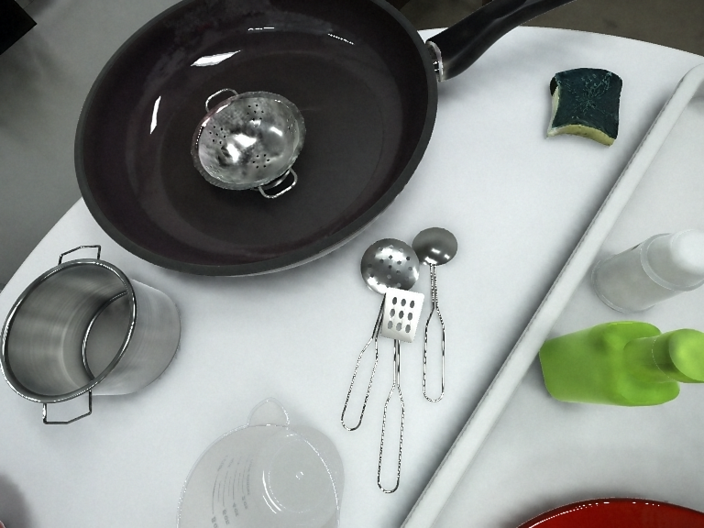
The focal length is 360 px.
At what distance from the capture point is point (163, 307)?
28.2 centimetres

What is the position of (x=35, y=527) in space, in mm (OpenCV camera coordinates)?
(-234, 195, 263)

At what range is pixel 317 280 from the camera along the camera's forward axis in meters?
0.30

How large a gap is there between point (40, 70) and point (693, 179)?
124.1cm

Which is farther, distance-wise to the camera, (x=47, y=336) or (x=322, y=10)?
(x=322, y=10)

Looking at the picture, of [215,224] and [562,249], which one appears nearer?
[562,249]

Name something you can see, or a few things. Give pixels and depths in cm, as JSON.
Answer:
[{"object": "white shaker", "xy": [676, 264], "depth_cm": 20.4}, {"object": "slotted turner", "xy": [419, 298], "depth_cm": 27.9}, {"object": "steel pot", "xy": [86, 304], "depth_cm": 29.9}, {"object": "sponge", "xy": [592, 112], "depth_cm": 30.8}, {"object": "steel colander", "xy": [238, 142], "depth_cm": 33.8}, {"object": "small steel ladle", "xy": [435, 250], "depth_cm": 29.4}]

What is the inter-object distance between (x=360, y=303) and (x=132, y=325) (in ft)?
0.53

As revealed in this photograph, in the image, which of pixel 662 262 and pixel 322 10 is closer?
pixel 662 262

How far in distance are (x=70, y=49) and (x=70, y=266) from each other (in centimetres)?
96.2

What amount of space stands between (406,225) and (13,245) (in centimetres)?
122.9

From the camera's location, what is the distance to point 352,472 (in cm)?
25.2

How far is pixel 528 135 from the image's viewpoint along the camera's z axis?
0.33m

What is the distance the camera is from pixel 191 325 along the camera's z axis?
301 millimetres

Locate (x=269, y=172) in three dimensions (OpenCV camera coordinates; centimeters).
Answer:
(-7.7, -8.4, 32.9)

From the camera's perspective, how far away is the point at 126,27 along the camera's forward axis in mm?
957

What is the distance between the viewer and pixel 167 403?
0.28m

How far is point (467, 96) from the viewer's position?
347 millimetres
